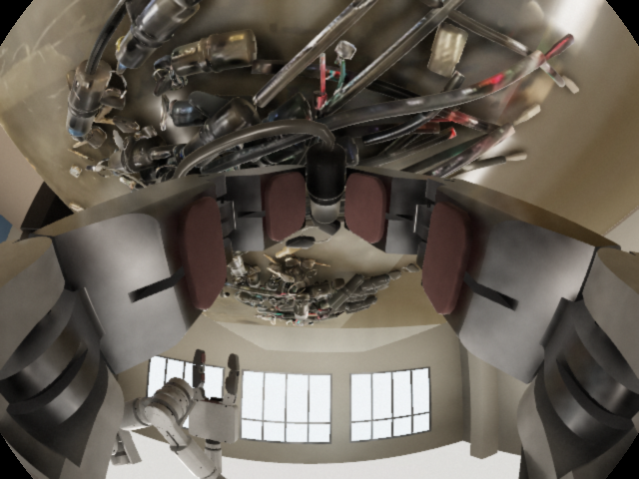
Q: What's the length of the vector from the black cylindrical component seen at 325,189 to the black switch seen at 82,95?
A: ~0.186 meters.
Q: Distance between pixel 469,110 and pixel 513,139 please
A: ~0.061 meters.
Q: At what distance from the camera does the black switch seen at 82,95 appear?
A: ~0.104 meters.
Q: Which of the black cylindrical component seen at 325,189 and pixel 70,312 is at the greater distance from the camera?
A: The black cylindrical component seen at 325,189.
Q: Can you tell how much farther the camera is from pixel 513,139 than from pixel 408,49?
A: ~0.069 meters.
